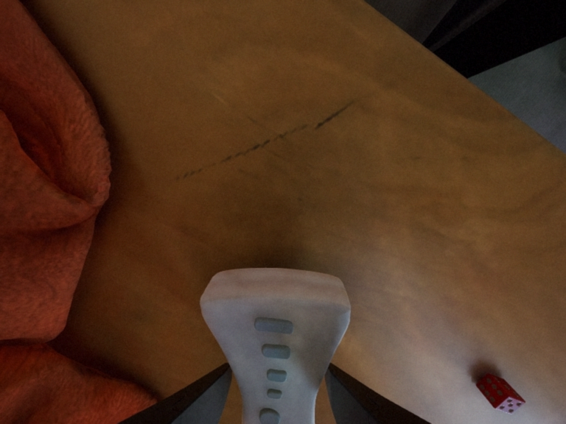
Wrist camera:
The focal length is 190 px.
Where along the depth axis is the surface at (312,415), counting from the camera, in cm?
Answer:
10 centimetres
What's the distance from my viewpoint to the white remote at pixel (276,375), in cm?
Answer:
9 centimetres
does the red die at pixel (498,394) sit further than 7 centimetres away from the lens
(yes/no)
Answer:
Yes
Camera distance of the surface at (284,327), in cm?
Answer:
8 centimetres
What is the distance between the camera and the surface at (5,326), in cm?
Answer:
10 centimetres
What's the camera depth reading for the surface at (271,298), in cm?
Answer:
8 centimetres
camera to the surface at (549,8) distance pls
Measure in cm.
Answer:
27 centimetres
